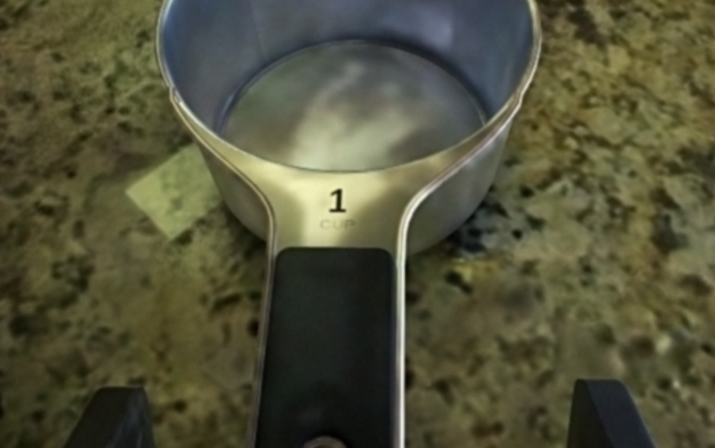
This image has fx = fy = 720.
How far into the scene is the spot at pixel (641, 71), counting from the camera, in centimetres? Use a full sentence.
In camera coordinates, the spot at pixel (641, 71) has a depth of 21.4 centimetres.
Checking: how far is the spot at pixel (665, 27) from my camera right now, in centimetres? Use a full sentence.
The camera sees the spot at pixel (665, 27) at a depth of 22.3 centimetres.
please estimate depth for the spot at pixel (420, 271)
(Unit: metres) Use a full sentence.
From the viewpoint of this photo, the spot at pixel (420, 271) is 0.182 metres away.
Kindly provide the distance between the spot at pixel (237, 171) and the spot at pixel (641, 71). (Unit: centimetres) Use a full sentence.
Measured in 3D, the distance from the spot at pixel (237, 171) to the spot at pixel (641, 71) is 13.6 centimetres.
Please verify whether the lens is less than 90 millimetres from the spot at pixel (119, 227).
no
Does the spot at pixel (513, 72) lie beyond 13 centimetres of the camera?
yes
